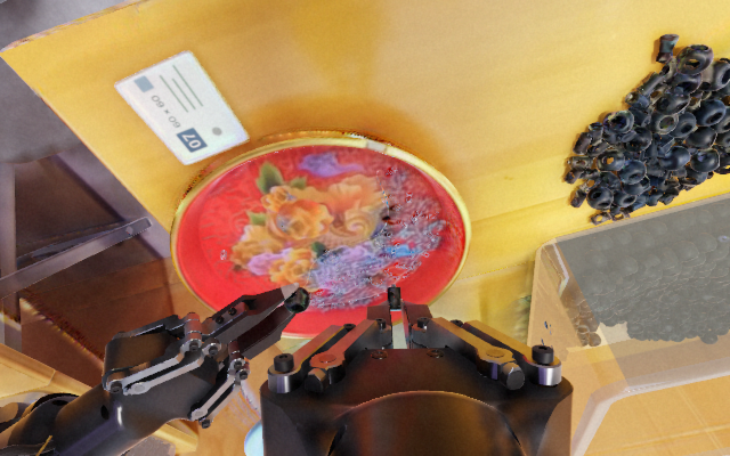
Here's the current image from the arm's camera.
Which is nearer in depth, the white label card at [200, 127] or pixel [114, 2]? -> the white label card at [200, 127]
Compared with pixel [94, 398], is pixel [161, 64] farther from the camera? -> nope
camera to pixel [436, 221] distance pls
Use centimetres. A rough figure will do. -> approx. 31 centimetres
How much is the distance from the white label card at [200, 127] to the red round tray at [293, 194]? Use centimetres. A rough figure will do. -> approx. 8 centimetres
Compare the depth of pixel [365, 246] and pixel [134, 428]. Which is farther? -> pixel [365, 246]
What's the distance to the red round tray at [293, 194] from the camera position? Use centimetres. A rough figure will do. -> approx. 28 centimetres
